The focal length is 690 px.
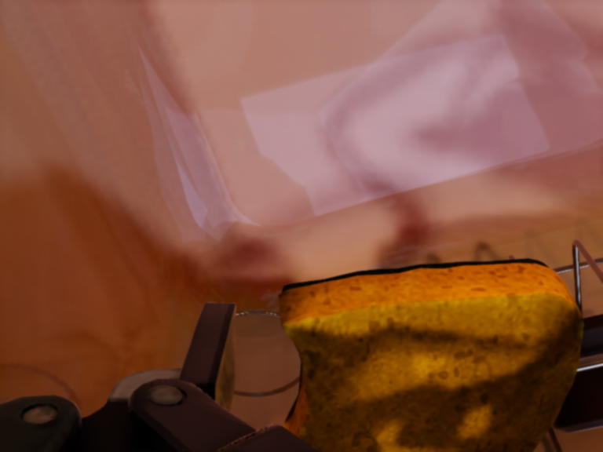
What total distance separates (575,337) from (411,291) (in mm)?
43

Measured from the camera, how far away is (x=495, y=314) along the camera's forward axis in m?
0.16

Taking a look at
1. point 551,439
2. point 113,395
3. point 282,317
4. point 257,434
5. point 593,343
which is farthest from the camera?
point 551,439

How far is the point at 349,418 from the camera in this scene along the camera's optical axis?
17.7 centimetres

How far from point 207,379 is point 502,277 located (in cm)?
7.8

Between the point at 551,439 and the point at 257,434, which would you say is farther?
the point at 551,439

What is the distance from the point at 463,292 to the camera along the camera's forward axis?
0.16 m

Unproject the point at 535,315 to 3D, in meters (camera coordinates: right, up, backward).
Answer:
(0.055, -0.021, -0.163)

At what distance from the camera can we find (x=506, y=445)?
18.8cm

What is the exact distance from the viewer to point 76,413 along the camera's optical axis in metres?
0.11

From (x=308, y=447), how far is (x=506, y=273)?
0.09 metres

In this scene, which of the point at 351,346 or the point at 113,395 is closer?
the point at 113,395

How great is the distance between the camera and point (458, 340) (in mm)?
165

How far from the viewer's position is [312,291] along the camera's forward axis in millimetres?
166

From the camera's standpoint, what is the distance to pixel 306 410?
0.18 metres

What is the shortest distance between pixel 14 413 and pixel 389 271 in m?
0.09

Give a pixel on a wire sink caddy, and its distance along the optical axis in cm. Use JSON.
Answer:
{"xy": [577, 246], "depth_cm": 23.9}

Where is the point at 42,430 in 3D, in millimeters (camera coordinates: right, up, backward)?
(-38, -30, -102)
